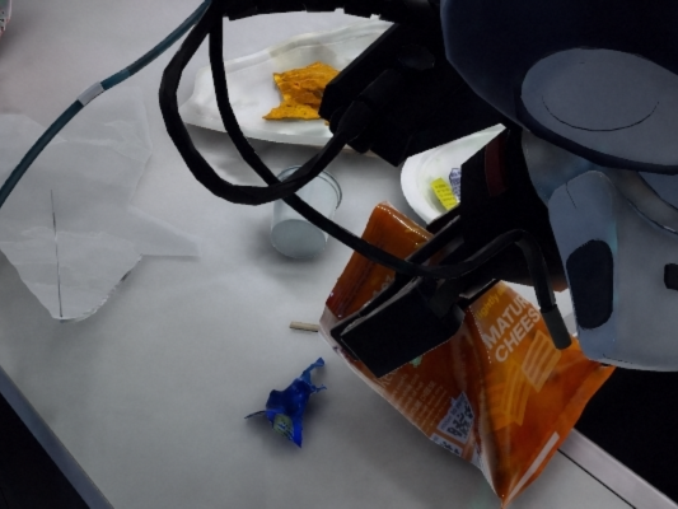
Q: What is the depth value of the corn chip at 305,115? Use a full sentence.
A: The corn chip at 305,115 lies at roughly 89.0 cm from the camera.
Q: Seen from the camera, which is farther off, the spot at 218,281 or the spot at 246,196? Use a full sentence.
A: In terms of distance to the camera, between the spot at 218,281 and the spot at 246,196 the larger belongs to the spot at 218,281.
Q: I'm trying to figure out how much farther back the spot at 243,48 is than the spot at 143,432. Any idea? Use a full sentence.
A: The front-to-back separation from the spot at 143,432 back to the spot at 243,48 is 36.3 cm.
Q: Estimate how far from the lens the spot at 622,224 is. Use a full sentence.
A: From the lens, the spot at 622,224 is about 40.1 cm away.
